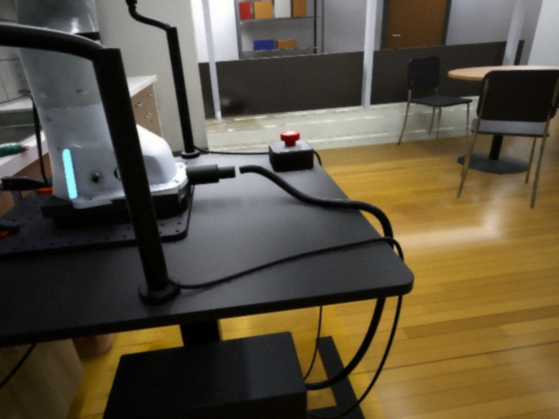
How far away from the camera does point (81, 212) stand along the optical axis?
53.1cm

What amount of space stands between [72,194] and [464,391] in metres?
1.284

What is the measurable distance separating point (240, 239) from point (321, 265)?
13.1cm

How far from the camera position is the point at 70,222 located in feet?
1.754

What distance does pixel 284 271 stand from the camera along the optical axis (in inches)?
17.46

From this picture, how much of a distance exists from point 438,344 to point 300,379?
91.7 centimetres

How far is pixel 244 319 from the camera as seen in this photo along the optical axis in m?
1.513

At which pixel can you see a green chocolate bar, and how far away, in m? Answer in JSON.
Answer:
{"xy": [10, 148], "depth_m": 0.859}

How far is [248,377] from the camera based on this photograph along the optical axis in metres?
0.668

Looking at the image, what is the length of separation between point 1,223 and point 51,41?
39.1 cm

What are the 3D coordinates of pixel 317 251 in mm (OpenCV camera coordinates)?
(50, 56, 474)

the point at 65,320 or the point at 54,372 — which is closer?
the point at 65,320

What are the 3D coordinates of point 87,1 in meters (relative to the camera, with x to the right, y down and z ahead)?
(-0.282, -0.306, 0.513)

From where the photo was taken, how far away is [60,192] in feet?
1.778

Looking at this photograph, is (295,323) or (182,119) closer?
(182,119)

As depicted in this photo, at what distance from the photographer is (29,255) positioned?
1.612ft

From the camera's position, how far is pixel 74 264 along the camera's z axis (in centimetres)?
47.4

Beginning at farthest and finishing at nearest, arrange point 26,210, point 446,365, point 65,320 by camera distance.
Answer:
point 446,365, point 26,210, point 65,320
